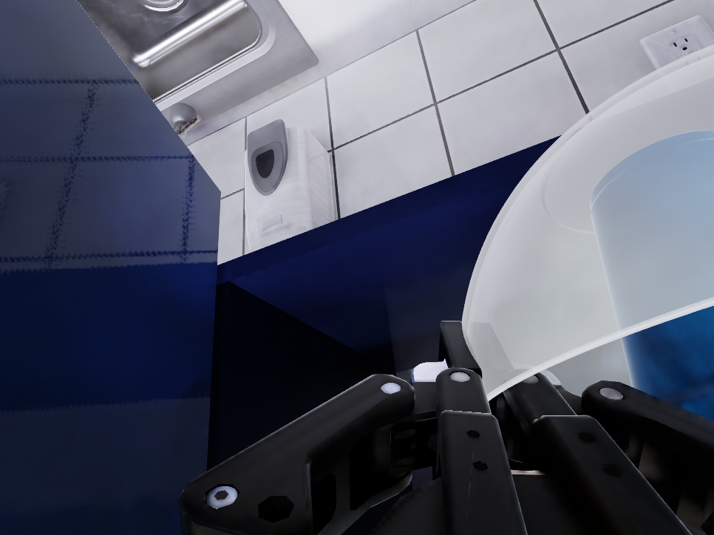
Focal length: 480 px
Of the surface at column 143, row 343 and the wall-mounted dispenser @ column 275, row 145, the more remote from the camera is the wall-mounted dispenser @ column 275, row 145.
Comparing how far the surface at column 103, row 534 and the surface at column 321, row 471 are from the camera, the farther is the surface at column 103, row 534.
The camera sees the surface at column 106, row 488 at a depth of 0.203 meters.
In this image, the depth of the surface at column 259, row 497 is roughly 0.081 meters.
